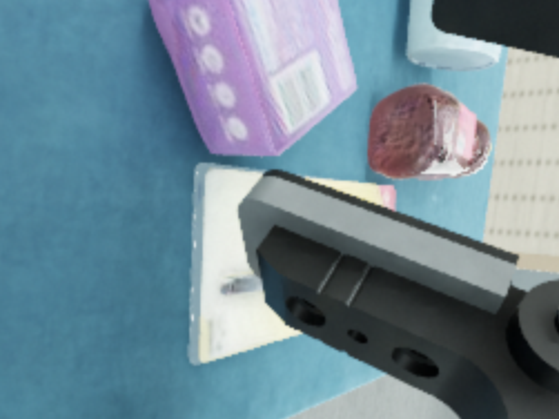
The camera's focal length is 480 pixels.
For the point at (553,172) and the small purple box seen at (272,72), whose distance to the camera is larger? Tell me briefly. That would be the point at (553,172).
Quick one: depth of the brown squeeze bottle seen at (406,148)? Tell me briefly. Roughly 31.8 cm.
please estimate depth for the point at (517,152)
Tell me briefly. About 80.1 cm from the camera.
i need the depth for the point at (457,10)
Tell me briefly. I'd say 12.8 cm.
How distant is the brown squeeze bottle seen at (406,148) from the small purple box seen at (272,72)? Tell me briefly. Best guess: 15.3 cm.
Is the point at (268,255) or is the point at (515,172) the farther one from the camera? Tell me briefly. The more distant is the point at (515,172).
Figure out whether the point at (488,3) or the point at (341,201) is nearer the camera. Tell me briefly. The point at (341,201) is nearer.
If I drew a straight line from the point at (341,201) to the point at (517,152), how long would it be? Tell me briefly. Just about 83.7 cm.
